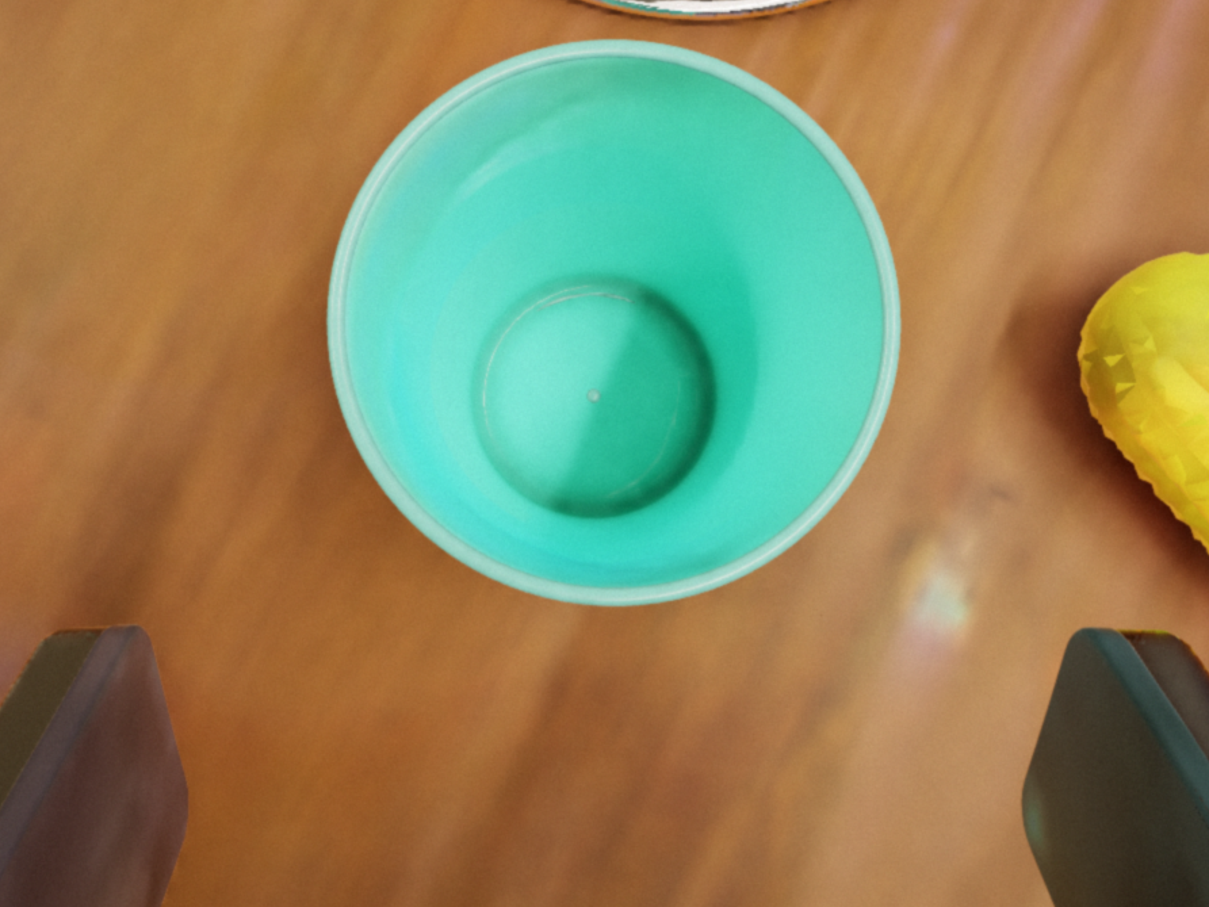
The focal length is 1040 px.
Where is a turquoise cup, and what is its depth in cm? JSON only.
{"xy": [653, 393], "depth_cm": 15.5}
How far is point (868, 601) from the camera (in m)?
0.155
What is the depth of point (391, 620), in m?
0.155
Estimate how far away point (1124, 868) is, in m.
0.069
